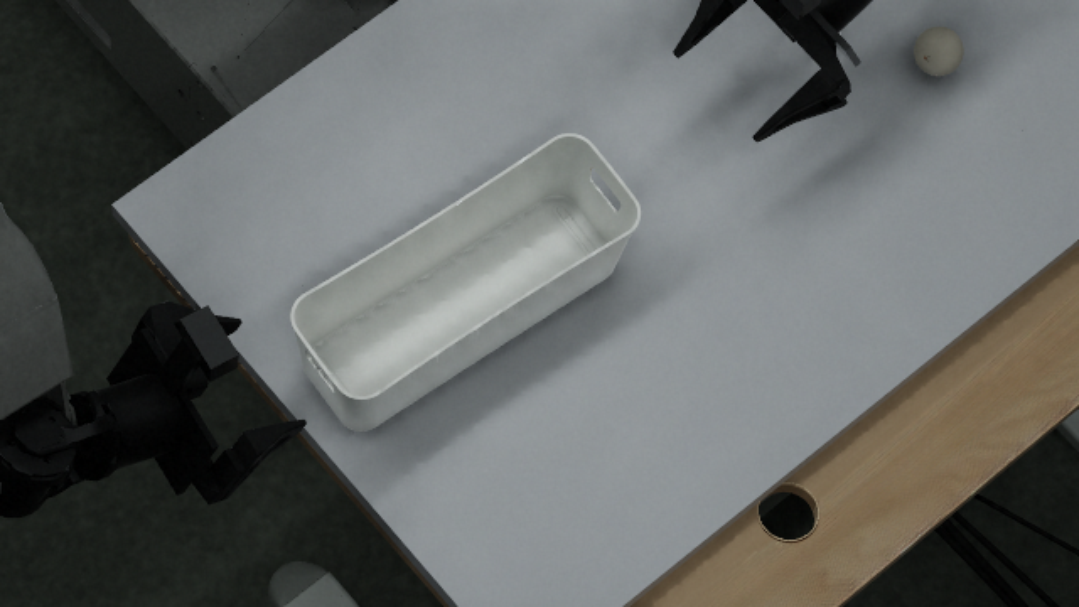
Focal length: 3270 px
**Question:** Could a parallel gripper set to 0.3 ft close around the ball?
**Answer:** yes

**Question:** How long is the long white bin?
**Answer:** about 0.9 ft

